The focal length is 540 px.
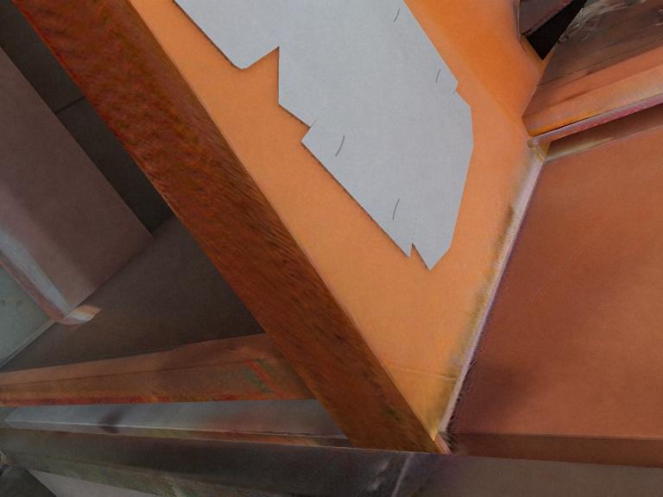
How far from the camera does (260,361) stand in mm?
384

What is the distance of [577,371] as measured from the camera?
0.32 metres

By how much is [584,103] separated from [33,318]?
0.94 m

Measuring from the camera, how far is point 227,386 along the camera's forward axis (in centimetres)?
42.9

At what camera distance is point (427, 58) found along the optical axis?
1.378ft

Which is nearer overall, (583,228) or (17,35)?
(583,228)

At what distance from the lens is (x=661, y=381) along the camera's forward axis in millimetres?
280

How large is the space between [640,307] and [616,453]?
0.10 meters

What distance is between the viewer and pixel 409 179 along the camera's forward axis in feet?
1.20

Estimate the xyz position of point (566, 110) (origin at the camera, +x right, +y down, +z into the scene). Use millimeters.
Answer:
(224, -132, 518)

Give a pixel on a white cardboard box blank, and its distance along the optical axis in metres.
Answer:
(362, 71), 0.351 metres

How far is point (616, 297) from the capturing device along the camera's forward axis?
34.7 centimetres

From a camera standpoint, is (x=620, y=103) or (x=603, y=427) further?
(x=620, y=103)

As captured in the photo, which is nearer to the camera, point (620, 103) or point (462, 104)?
point (462, 104)

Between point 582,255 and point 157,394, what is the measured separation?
1.264ft

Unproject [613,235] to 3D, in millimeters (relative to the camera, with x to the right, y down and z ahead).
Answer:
(208, -9, 401)

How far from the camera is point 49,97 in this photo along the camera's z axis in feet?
3.54

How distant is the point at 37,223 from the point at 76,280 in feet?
0.39
